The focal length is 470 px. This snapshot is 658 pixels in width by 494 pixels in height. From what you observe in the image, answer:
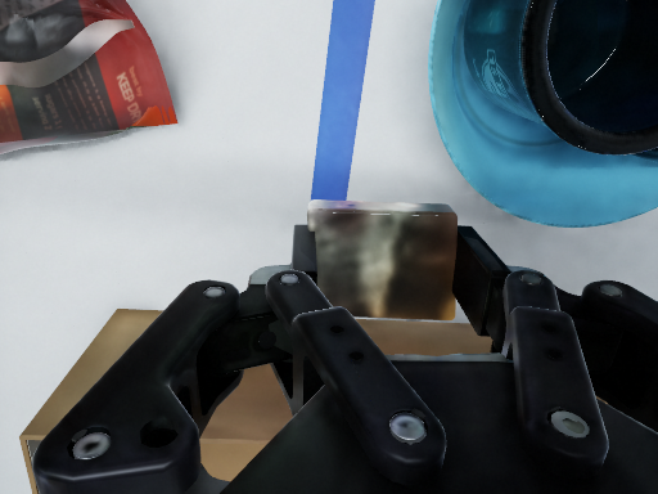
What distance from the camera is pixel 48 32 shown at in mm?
214

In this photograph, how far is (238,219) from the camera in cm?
31.8

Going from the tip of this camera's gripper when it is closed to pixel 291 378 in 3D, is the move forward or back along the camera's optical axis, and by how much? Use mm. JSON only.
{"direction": "back", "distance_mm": 51}

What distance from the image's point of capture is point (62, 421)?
0.249 feet

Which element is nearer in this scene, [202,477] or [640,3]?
[202,477]

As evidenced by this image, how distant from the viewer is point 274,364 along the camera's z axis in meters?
0.12

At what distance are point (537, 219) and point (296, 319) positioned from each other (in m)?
0.20

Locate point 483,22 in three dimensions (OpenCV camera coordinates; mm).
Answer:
(77, -112, 236)

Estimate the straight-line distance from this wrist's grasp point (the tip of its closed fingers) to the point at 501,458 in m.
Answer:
0.10

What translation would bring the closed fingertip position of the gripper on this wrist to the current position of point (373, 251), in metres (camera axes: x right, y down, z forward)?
(-0.004, 0.002, -0.012)

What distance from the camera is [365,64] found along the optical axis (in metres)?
0.28

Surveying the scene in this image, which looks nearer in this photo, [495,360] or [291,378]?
[495,360]

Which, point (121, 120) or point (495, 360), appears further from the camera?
point (121, 120)

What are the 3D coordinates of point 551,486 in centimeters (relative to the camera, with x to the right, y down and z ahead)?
(3.3, 3.5, 7.0)

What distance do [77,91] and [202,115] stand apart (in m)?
0.07

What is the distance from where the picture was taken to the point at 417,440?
7.0cm

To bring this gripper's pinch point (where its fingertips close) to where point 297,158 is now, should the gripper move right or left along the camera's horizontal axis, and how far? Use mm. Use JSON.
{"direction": "left", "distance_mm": 39}

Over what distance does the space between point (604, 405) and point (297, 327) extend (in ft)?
0.20

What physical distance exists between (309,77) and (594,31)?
0.531ft

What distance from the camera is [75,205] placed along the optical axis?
12.16 inches

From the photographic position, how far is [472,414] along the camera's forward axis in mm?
83

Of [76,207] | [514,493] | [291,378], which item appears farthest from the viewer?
[76,207]

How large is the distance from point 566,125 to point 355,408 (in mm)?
178

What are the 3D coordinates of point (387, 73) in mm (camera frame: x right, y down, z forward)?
(35, -105, 285)

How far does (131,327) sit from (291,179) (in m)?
0.15

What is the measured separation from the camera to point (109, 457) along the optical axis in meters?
0.07

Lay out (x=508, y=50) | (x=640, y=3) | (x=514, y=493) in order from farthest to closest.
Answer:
(x=640, y=3) > (x=508, y=50) > (x=514, y=493)
